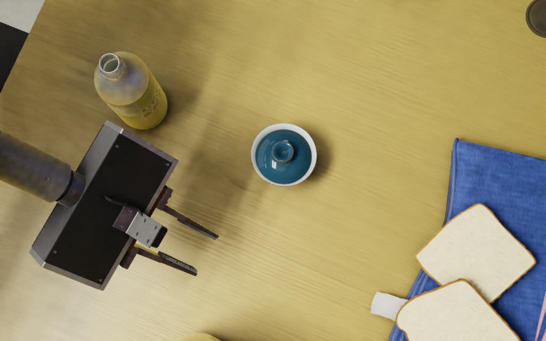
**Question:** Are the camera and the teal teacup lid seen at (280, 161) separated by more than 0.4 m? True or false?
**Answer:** True.

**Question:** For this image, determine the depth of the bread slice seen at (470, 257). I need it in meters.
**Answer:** 0.952

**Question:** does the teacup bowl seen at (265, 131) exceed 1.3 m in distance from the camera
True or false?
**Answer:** False.

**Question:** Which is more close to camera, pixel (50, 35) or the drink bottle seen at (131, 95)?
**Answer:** drink bottle seen at (131, 95)

